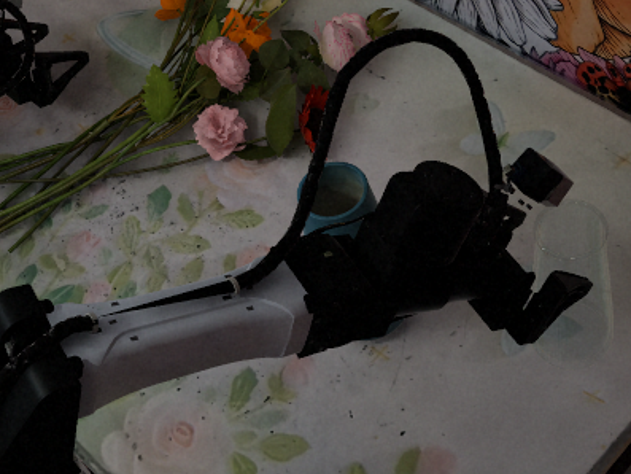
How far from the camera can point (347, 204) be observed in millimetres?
1064

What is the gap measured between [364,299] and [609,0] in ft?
1.85

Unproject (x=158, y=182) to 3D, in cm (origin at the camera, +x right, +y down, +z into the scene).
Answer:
(-19.6, -6.9, 132.2)

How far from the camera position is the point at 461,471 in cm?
102.9

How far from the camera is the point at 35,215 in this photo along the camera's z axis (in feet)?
4.36

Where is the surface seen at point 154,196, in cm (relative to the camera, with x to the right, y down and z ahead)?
(-19.8, -5.0, 130.9)

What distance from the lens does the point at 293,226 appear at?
759 millimetres

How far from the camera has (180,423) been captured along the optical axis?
44.23 inches

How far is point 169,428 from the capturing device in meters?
1.12

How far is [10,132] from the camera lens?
142.2 centimetres

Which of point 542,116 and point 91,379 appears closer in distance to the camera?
point 91,379

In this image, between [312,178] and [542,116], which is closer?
[312,178]

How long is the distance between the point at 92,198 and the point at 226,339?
0.65m

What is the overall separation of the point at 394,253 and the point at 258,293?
0.11 metres

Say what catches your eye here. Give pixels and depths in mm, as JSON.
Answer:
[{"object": "pale pink flower spray", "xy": [339, 34], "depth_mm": 1307}, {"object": "pink peony spray", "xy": [220, 143], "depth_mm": 1299}]

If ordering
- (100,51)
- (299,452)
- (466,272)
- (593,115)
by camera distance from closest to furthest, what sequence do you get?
(466,272) < (299,452) < (593,115) < (100,51)

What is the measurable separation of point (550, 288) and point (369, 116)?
0.51 m

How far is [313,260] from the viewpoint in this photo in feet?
2.57
